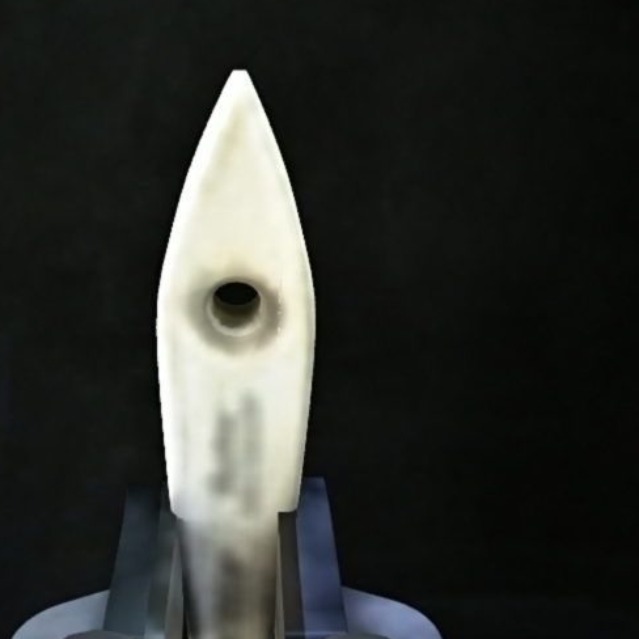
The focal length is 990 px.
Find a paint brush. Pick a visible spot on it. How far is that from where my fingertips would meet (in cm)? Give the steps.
Where the fingertips would meet: at (228, 539), depth ≈ 15.2 cm
Paint brush: at (223, 359), depth ≈ 13.2 cm
Ahead = object depth - fingertip depth = 13.2 - 15.2 = -2.0 cm
Right of the fingertips ≈ -0.1 cm
Down from the fingertips ≈ -2.9 cm
Distance = √(ahead² + right² + down²) = √((-2.0)² + (-0.1)² + (-2.9)²) = 3.5 cm
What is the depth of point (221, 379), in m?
0.132
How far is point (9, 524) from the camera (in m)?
0.203
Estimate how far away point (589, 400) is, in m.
0.195
